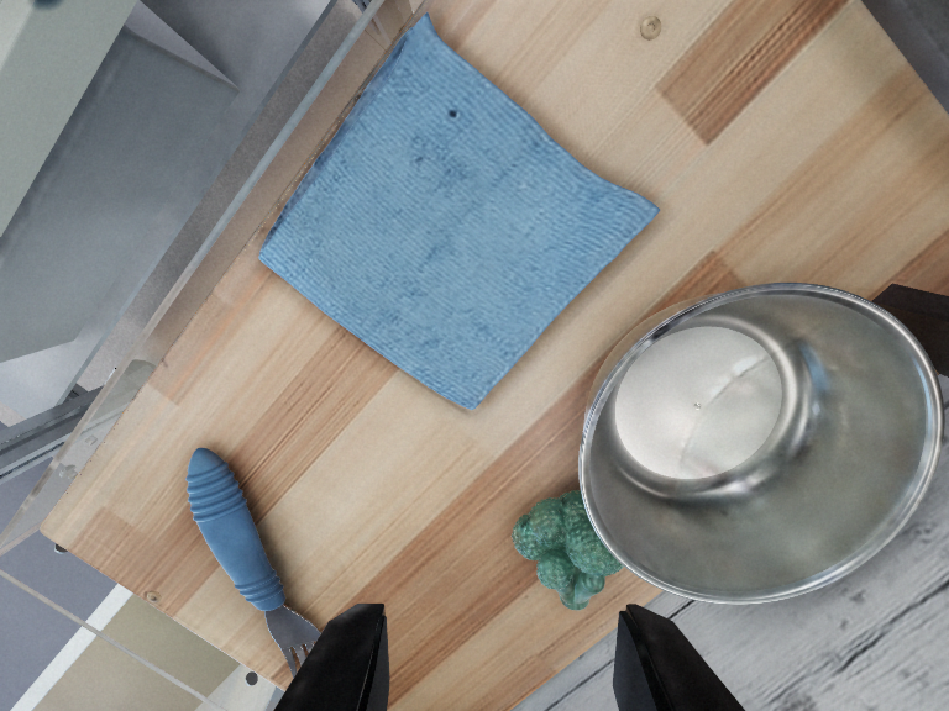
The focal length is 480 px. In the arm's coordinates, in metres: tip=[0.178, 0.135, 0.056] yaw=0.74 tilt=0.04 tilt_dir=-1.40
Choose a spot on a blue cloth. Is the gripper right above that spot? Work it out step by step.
Blue cloth: pixel (473, 221)
Spot straight below the gripper: (493, 437)
Error right in the picture ≈ -0.009 m
Error up in the picture ≈ 0.094 m
Picture right, in the arm's axes = (cos(yaw), sin(yaw)) = (cos(0.74), sin(0.74)) = (0.738, 0.674)
Picture up, in the arm's axes = (-sin(yaw), cos(yaw)) = (-0.674, 0.738)
Move = error right * picture right + error up * picture up = -0.009 * (0.738, 0.674) + 0.094 * (-0.674, 0.738) = (-0.070, 0.063) m
Target = tip + move = (0.178, 0.135) + (-0.070, 0.063) = (0.108, 0.198) m
Distance to move = sqrt((-0.070)^2 + 0.063^2) = 0.094 m
Lined up (within 0.02 m)? 0.094 >= 0.02, so no
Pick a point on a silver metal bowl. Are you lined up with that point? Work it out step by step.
Silver metal bowl: pixel (739, 409)
Spot straight below the gripper: (493, 437)
Error right in the picture ≈ 0.106 m
Error up in the picture ≈ 0.015 m
Picture right, in the arm's axes = (cos(yaw), sin(yaw)) = (cos(0.74), sin(0.74)) = (0.738, 0.674)
Picture up, in the arm's axes = (-sin(yaw), cos(yaw)) = (-0.674, 0.738)
Move = error right * picture right + error up * picture up = 0.106 * (0.738, 0.674) + 0.015 * (-0.674, 0.738) = (0.068, 0.083) m
Target = tip + move = (0.178, 0.135) + (0.068, 0.083) = (0.246, 0.218) m
Distance to move = sqrt(0.068^2 + 0.083^2) = 0.107 m
Lined up (within 0.02 m)? 0.107 >= 0.02, so no
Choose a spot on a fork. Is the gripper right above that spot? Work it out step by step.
Fork: pixel (293, 628)
Spot straight below the gripper: (493, 437)
Error right in the picture ≈ -0.101 m
Error up in the picture ≈ -0.106 m
Picture right, in the arm's axes = (cos(yaw), sin(yaw)) = (cos(0.74), sin(0.74)) = (0.738, 0.674)
Picture up, in the arm's axes = (-sin(yaw), cos(yaw)) = (-0.674, 0.738)
Move = error right * picture right + error up * picture up = -0.101 * (0.738, 0.674) + (-0.106) * (-0.674, 0.738) = (-0.003, -0.146) m
Target = tip + move = (0.178, 0.135) + (-0.003, -0.146) = (0.175, -0.011) m
Distance to move = sqrt((-0.003)^2 + (-0.146)^2) = 0.146 m
Lined up (within 0.02 m)? 0.146 >= 0.02, so no
